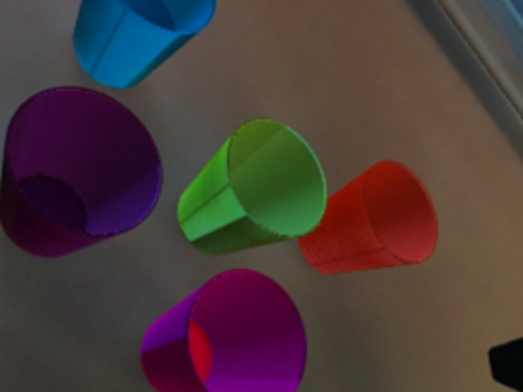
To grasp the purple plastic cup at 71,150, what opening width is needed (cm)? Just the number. 7.6
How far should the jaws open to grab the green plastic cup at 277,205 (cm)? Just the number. 6.9
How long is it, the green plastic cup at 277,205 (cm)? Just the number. 9.7
